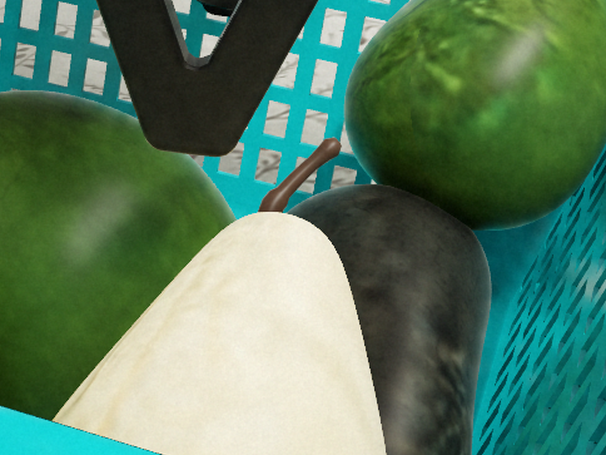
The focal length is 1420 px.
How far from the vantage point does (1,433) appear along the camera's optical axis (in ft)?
0.478

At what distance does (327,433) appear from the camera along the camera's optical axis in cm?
21.3

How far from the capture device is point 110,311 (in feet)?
0.853

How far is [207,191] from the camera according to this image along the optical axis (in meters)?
0.284

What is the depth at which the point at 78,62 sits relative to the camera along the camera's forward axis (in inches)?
15.36

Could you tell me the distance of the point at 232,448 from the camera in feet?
0.670

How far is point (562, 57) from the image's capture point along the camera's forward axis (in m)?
0.292

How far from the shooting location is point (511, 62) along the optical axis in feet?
0.947

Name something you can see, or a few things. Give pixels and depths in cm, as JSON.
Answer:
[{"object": "green wrinkled fruit", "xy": [478, 78], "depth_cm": 28.9}]

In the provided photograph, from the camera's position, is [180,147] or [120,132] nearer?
[180,147]

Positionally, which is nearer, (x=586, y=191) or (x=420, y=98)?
(x=420, y=98)

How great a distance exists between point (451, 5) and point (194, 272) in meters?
0.099

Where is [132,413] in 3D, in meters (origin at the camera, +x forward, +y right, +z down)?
(0.209, -0.025, 0.027)

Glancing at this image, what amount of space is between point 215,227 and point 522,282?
0.107 m

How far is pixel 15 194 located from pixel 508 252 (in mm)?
152

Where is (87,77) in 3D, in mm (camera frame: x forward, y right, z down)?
(469, -71, -50)
